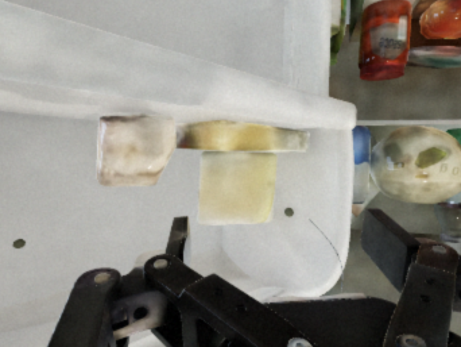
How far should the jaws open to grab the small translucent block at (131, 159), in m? Side to side, the width of the small translucent block at (131, 159) is about 0.041 metres.
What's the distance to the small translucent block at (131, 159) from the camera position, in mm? From the lens, the small translucent block at (131, 159) is about 177 millimetres away.
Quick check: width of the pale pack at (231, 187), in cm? The estimated width of the pale pack at (231, 187) is 4.4 centimetres.
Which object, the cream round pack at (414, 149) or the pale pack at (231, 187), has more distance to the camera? Of the cream round pack at (414, 149) and the pale pack at (231, 187), the more distant from the viewpoint is the cream round pack.
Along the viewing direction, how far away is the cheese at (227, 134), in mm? The cheese at (227, 134) appears at a camera distance of 191 millimetres.
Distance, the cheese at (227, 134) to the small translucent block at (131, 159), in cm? The 3D distance between the cheese at (227, 134) and the small translucent block at (131, 159) comes to 5.6 centimetres.
